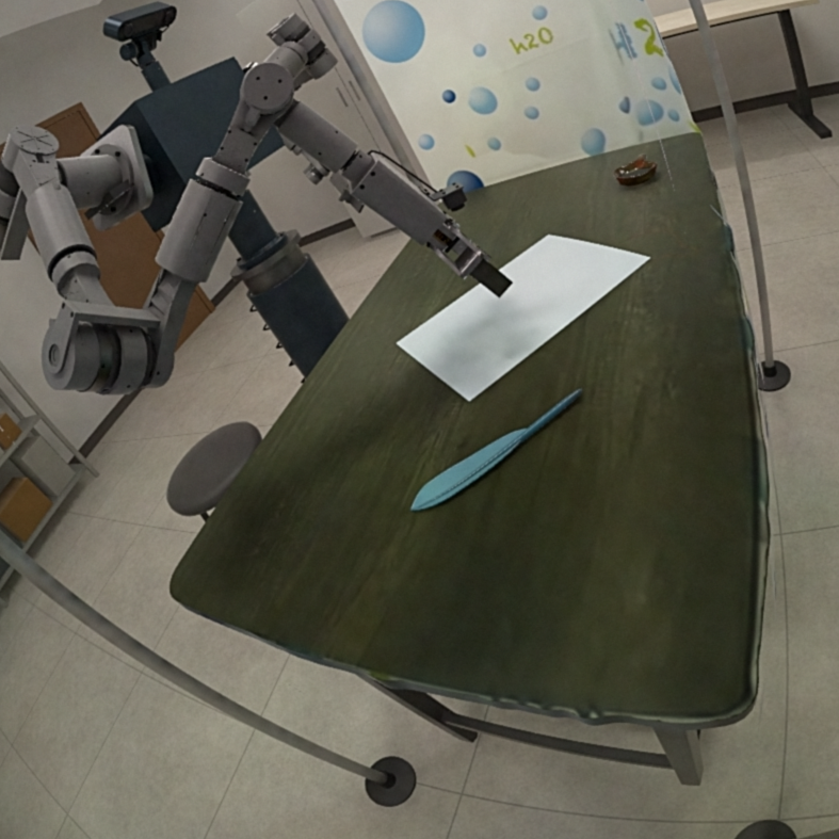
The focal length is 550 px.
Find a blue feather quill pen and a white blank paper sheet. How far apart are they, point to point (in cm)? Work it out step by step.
Blue feather quill pen: at (445, 482), depth ~ 50.1 cm
White blank paper sheet: at (560, 265), depth ~ 72.8 cm
Difference in the image plane ~ 29.1 cm
Depth difference = 72.8 - 50.1 = 22.7 cm
Total distance = sqrt(difference in the image plane**2 + depth difference**2) = sqrt(29.1**2 + 22.7**2) = 36.9 cm
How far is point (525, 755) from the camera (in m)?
0.853
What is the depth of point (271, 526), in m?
0.565
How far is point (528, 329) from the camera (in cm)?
64.1
